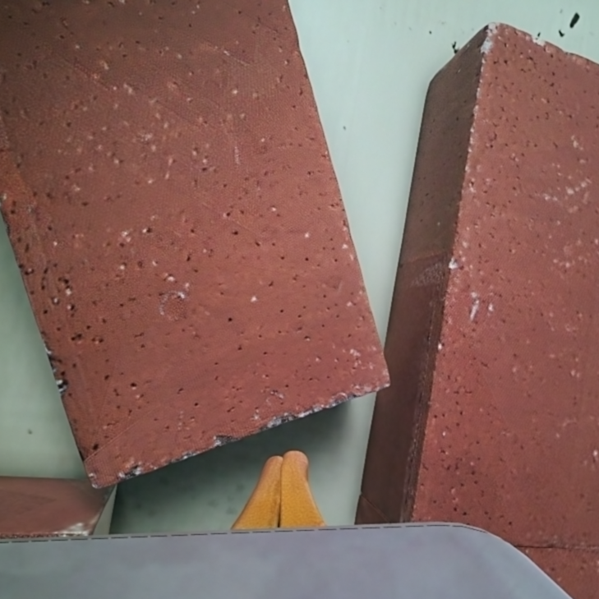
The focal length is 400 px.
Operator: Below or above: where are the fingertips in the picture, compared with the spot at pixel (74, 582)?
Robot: above
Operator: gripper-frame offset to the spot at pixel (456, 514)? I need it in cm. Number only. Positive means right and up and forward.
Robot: (7.3, -3.7, 1.9)
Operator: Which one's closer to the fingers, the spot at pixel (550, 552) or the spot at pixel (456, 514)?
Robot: spot at pixel (456, 514)
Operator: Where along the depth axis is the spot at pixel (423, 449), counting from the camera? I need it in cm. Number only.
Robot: 17.2
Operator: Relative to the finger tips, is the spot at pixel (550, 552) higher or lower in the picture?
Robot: lower
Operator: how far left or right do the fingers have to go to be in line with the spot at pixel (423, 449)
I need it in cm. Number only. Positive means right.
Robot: 5.8
